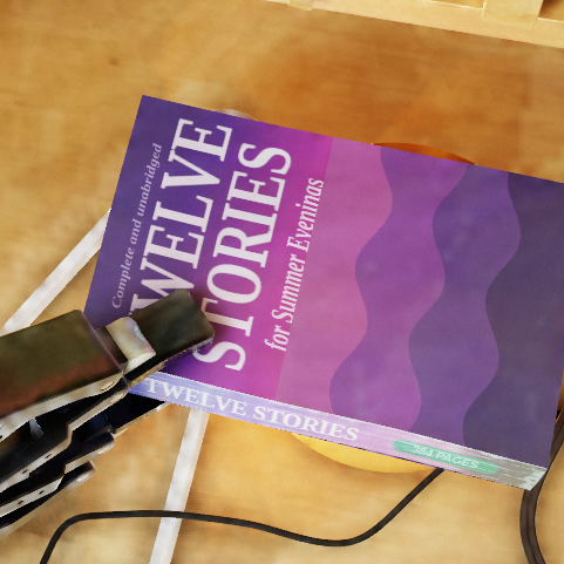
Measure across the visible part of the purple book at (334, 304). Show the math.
True size ≈ 11.0 cm
Endpoints: (305, 436), (370, 144)
Apparent size = sqrt((370 - 305)^2 + (436 - 144)^2) = 299 px
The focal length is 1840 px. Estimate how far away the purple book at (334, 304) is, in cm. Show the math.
Depth = focal length * true size / apparent size = 1840 * 11.0 / 299 = 67.7 cm
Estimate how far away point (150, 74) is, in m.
0.781
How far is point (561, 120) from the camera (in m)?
0.766
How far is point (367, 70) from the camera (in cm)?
77.8
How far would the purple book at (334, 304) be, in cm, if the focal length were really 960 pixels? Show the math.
Depth = focal length * true size / apparent size = 960 * 11.0 / 299 = 35.3 cm
